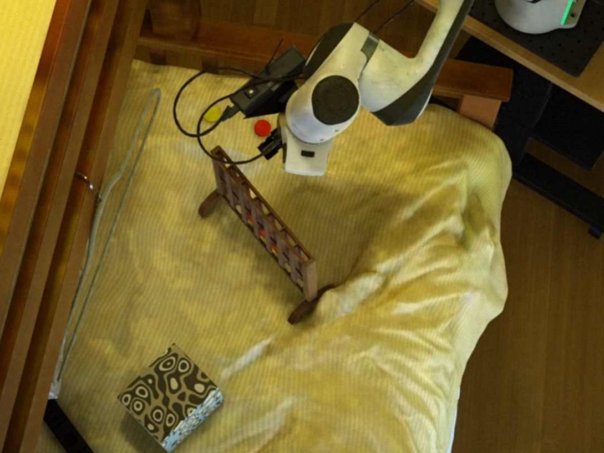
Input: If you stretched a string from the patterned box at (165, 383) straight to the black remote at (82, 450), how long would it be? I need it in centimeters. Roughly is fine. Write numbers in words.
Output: Nineteen centimetres
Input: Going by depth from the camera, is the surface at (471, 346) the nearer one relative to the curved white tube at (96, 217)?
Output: No
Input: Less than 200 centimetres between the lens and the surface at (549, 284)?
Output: No
